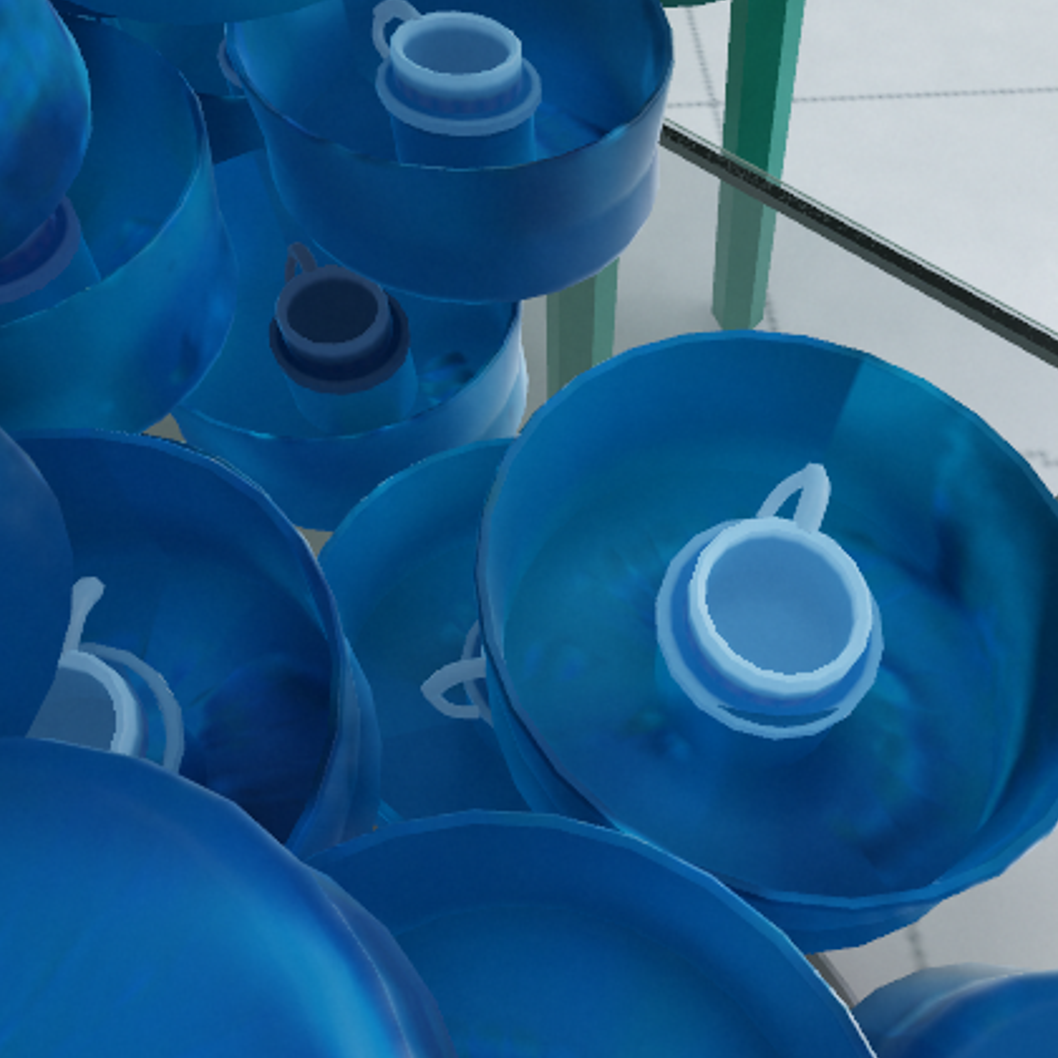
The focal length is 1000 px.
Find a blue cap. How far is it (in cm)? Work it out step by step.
Position in the image: (736, 568)
Endpoints: (671, 853), (922, 378)
Apparent span = √((922 - 671)² + (853 - 378)²) = 537 px
Physical span ≈ 5.5 cm
Distance from the camera = focal length × physical span / apparent span = 1000 × 5.5 / 537 = 10.2 cm
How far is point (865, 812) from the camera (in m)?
0.103
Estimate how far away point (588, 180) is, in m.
0.122
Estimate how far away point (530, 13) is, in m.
0.153
